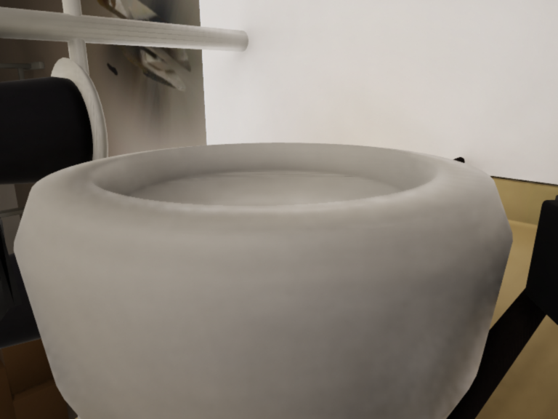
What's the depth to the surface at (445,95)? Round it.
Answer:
It's about 24 cm away.
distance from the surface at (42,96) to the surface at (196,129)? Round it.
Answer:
150 cm or so.
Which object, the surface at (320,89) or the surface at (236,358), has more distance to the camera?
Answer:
The surface at (320,89) is the more distant one.
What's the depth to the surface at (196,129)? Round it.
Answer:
I'd estimate 171 cm.
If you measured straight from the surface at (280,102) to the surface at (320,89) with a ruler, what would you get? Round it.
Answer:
approx 4 cm
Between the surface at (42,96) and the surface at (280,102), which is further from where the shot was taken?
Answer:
The surface at (280,102), I'd say.
